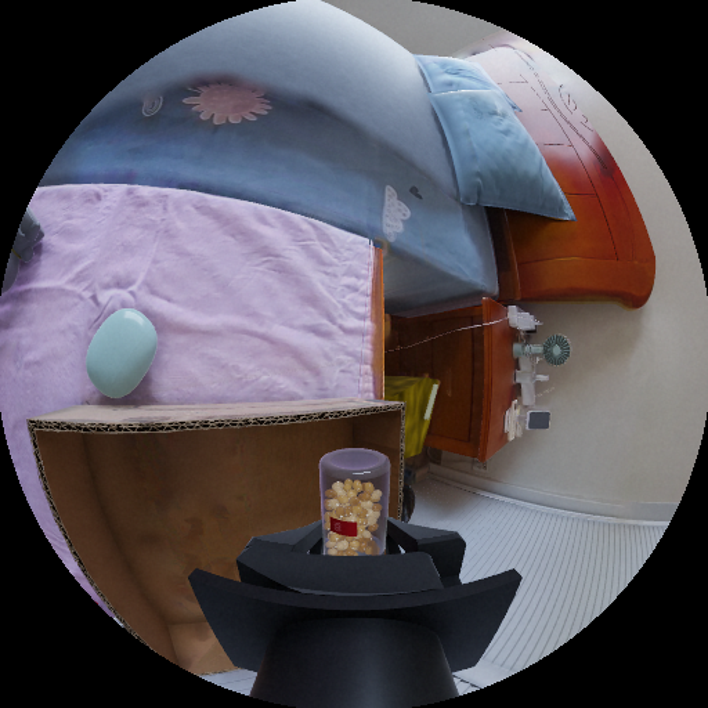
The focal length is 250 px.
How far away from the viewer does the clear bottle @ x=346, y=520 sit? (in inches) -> 4.4in
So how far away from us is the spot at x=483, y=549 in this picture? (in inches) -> 21.9in
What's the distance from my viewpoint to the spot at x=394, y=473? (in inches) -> 7.4in
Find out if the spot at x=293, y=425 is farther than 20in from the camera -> nope
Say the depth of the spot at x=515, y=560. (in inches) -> 18.0in
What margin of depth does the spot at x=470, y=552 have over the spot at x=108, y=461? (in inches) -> 18.0in
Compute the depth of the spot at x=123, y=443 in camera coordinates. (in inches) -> 4.3in
